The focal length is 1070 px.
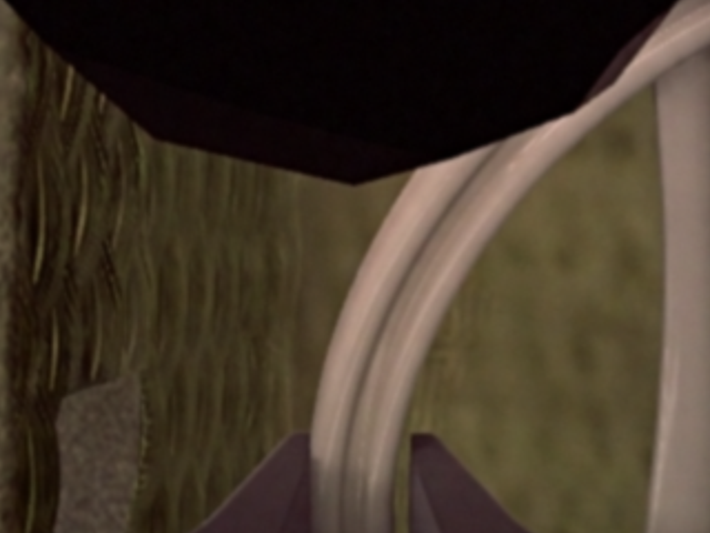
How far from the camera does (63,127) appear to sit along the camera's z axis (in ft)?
0.639

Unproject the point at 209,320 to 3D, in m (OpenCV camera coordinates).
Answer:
(-0.033, 0.012, 0.247)

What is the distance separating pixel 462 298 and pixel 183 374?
0.252 ft

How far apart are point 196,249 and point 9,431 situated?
0.068 m

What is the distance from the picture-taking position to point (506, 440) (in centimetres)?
27.5

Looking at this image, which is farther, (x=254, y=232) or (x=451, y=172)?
(x=254, y=232)

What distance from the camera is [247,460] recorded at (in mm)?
270

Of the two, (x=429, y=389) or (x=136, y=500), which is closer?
(x=136, y=500)

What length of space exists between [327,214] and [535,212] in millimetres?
56

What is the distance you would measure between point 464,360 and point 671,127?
176 millimetres

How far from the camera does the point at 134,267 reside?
22.0 cm

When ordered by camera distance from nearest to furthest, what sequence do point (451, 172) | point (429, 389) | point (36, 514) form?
point (451, 172), point (36, 514), point (429, 389)

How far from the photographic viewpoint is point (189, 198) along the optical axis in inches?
9.24

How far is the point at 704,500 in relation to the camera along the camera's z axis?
12.6 centimetres

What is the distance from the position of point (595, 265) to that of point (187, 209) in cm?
10.1

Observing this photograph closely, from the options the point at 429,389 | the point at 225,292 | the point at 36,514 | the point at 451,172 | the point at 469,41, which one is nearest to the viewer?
the point at 469,41

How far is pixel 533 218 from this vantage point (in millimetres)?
268

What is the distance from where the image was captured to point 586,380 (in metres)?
0.266

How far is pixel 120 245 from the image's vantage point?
0.214 meters

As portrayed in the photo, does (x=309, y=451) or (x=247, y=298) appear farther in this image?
(x=247, y=298)

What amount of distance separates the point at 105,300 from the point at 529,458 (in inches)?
4.74

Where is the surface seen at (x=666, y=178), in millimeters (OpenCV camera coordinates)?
(32, -9, 108)

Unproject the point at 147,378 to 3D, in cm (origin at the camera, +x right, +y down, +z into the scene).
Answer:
(-4.4, 2.4, 23.0)
